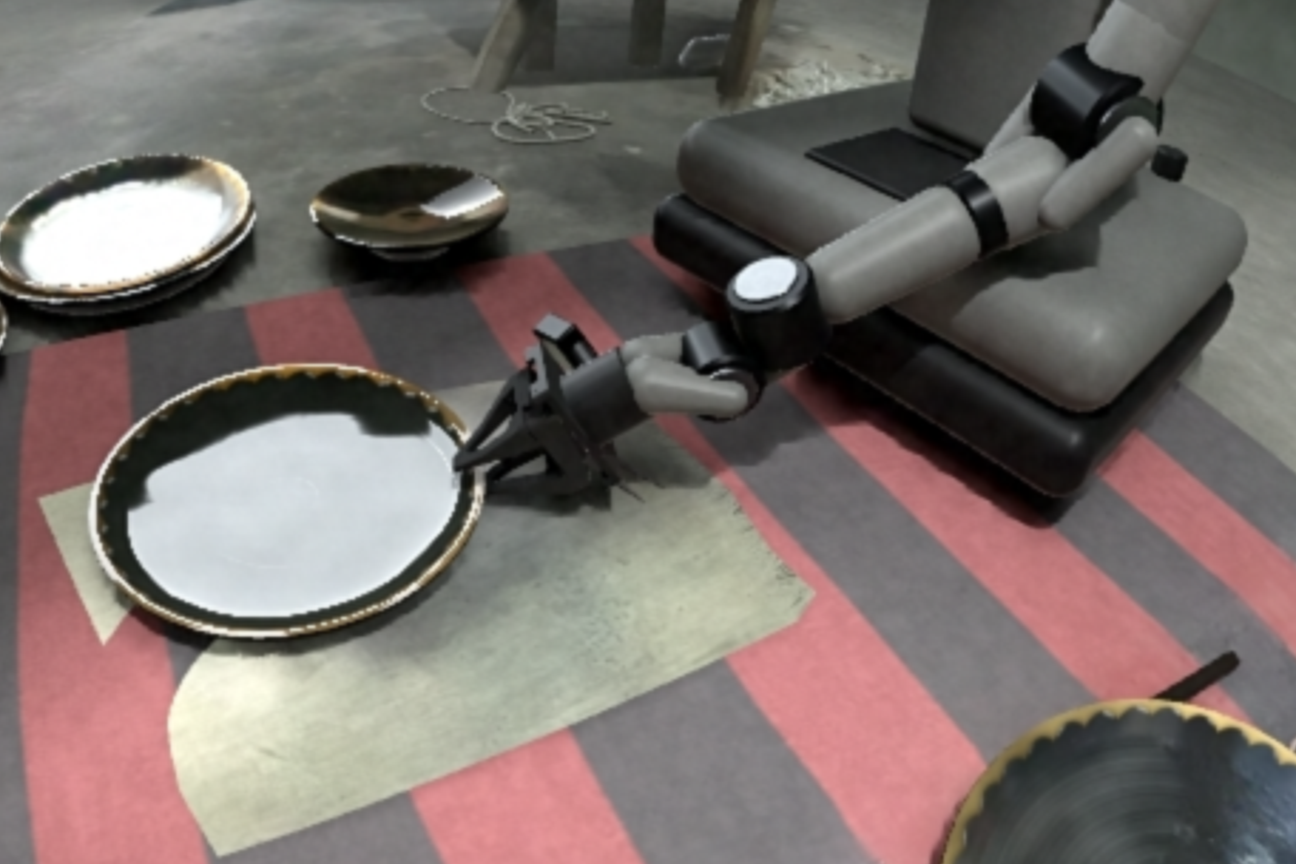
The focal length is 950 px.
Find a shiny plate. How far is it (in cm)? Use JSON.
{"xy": [171, 231], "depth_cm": 100.9}
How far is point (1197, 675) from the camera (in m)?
0.573
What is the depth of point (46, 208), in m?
1.015
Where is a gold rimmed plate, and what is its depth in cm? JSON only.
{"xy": [268, 532], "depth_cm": 65.3}
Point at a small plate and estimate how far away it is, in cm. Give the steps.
Location: (416, 194)
Endpoints: (310, 207), (508, 207)
Span in pixels = 508 - 310 = 198 px
Actual span ≈ 21.6 cm
Distance = focal length × actual span / span in pixels = 950 × 21.6 / 198 = 103.6 cm
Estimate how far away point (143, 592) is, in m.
0.575
